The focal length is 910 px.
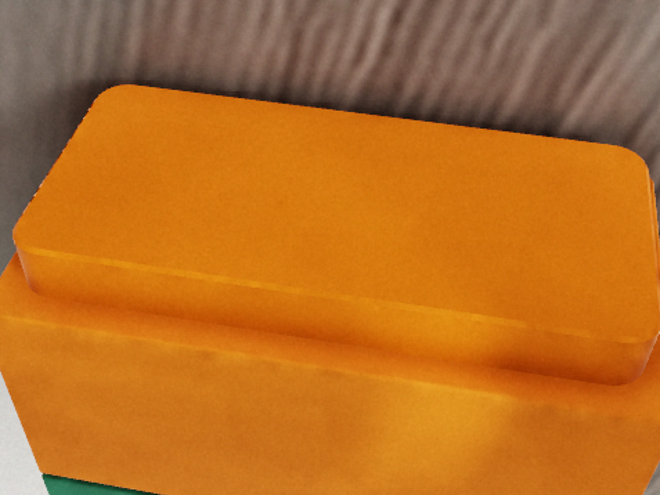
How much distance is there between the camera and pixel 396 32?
0.09 metres

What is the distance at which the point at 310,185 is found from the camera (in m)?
0.09

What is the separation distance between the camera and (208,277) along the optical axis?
81 millimetres

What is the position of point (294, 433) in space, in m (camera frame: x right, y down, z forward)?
(-0.004, 0.018, 0.090)

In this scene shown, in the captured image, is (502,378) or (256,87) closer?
(502,378)

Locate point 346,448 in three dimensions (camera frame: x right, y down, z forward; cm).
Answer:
(0.2, 2.0, 9.0)

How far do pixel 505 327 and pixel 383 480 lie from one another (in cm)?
2.4

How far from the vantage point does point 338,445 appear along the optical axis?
90 millimetres

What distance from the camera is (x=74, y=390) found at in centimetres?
9.2

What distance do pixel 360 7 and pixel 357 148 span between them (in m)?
0.01

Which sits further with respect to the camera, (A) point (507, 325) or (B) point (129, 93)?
(B) point (129, 93)

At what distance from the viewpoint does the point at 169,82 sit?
0.10 m

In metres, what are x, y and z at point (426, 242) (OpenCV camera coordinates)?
(0.009, 0.000, 0.084)

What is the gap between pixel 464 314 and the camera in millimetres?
78

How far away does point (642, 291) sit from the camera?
8.0 centimetres

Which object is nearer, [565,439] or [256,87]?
[565,439]

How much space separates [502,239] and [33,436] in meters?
0.06

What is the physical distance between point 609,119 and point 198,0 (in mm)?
46

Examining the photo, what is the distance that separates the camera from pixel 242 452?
0.09 metres

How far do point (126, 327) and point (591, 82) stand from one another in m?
0.05

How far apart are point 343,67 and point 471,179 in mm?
19
